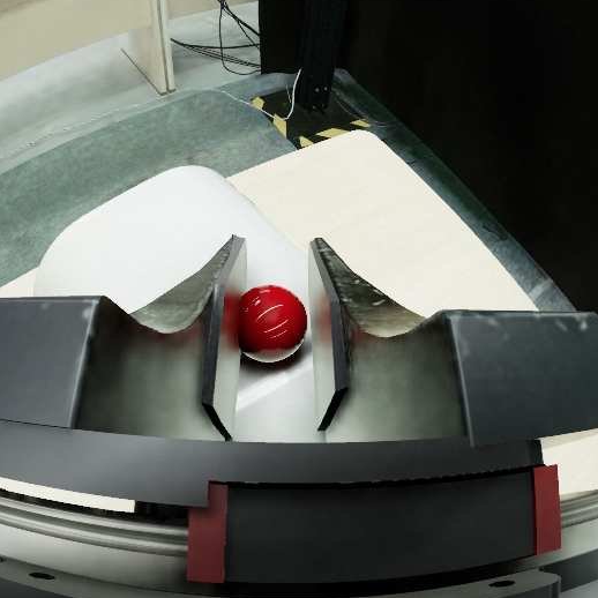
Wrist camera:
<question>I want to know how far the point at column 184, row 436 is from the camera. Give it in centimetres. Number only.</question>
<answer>6.7</answer>
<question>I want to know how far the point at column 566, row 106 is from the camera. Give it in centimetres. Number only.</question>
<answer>86.0</answer>
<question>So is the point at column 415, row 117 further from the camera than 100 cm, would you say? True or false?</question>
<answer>true</answer>
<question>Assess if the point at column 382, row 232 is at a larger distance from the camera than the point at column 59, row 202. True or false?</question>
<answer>false</answer>
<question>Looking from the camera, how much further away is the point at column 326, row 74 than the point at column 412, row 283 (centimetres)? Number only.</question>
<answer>99.8</answer>
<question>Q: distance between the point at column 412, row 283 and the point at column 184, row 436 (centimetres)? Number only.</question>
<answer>38.6</answer>
